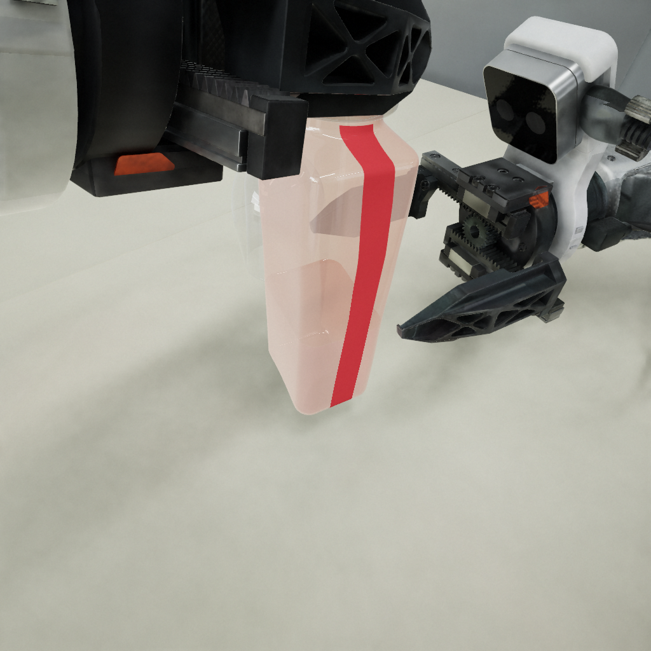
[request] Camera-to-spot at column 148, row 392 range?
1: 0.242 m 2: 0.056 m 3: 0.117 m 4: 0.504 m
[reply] 1: 0.242 m
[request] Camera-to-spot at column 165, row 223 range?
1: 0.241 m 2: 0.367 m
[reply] 2: 0.367 m
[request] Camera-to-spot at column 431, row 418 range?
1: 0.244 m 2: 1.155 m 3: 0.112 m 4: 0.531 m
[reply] 1: 0.244 m
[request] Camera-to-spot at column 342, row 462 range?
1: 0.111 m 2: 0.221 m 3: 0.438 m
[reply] 2: 0.221 m
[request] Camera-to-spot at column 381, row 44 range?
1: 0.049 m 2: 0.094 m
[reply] 2: 0.094 m
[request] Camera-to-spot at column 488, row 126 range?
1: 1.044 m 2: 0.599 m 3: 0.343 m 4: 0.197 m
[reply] 2: 0.599 m
